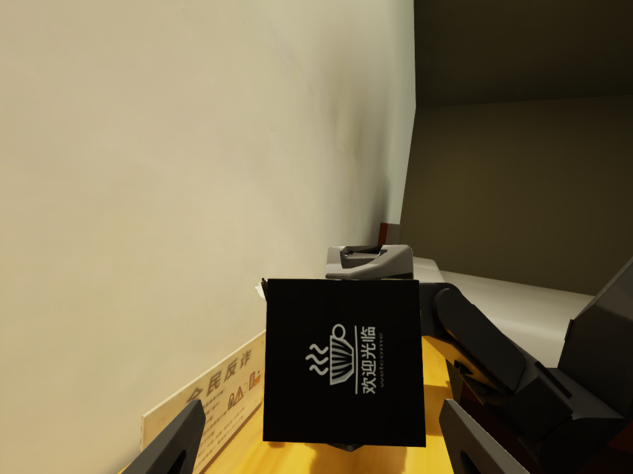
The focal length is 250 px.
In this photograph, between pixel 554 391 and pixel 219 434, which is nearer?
pixel 219 434

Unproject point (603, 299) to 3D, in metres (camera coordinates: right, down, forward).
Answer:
(0.387, 0.085, 0.330)

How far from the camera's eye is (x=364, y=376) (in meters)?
0.121

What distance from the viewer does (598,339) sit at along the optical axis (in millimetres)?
330

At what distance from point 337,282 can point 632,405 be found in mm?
444

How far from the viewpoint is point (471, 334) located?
0.907 ft

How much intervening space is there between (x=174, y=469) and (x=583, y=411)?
461 mm

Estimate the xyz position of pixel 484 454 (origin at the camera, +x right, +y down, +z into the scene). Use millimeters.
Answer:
(52, 67, 76)

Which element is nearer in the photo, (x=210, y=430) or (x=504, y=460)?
(x=504, y=460)

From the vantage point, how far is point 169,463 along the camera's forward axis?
0.078 meters

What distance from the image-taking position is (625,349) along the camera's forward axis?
0.989ft

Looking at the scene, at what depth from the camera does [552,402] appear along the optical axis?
0.292 m

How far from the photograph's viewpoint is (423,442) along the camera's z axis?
0.117 meters

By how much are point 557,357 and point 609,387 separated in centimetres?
141.4

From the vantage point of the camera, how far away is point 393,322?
0.406 ft

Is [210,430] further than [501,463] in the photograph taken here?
Yes

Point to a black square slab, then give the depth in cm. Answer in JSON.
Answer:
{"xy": [358, 362], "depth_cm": 12.2}

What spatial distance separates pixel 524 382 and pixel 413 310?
290 mm
